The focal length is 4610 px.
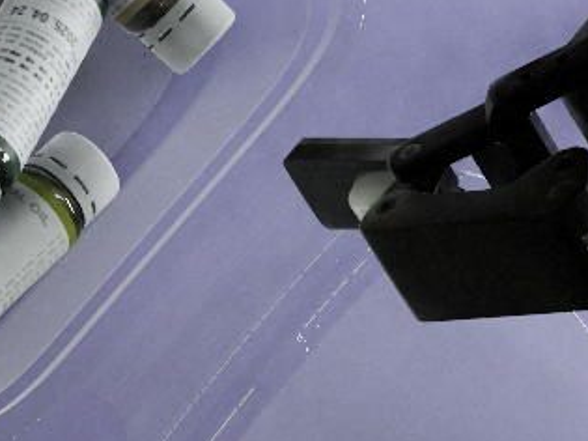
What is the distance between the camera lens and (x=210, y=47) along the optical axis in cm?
114.0

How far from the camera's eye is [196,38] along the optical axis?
113.9 centimetres

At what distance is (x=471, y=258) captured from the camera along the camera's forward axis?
3.159ft

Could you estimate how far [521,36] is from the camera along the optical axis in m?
1.207

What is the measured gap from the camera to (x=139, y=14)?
3.733 feet

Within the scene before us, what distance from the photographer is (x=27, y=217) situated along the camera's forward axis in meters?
1.112

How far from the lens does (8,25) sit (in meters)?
1.121

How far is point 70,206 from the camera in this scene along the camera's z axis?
1118 mm

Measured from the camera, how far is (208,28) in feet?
3.737
